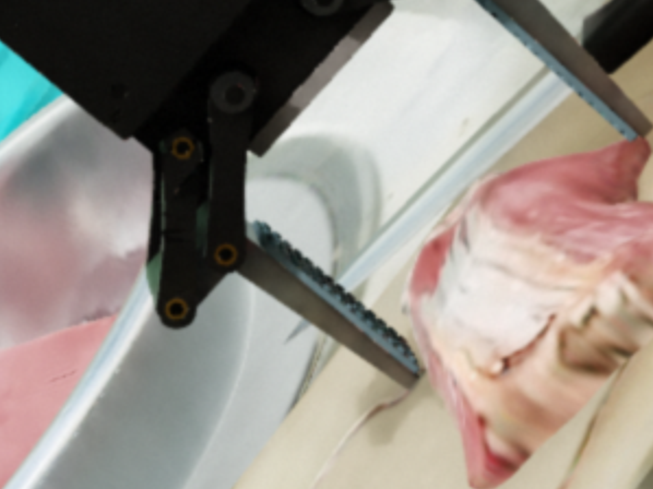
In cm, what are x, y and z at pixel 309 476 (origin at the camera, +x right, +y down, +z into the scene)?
(-0.5, 7.1, 72.0)

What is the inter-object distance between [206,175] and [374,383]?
0.100 m

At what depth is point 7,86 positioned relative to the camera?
119.6 cm

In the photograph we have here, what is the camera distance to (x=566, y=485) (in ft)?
1.952

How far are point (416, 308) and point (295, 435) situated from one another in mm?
69

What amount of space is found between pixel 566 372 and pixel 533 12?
0.101 meters

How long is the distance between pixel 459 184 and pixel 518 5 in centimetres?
14.1

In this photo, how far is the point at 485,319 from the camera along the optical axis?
0.645 metres

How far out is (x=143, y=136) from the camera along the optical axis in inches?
24.87

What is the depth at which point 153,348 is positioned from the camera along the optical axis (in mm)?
778

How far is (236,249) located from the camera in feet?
2.103

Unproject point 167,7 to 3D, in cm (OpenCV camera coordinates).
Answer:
(-4.1, -6.1, 61.4)

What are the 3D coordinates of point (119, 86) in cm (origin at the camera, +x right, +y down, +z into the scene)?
(-5.4, -4.1, 61.9)

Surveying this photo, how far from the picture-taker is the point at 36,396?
0.908 m

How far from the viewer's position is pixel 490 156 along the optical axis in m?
0.764

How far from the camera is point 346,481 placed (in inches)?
27.46
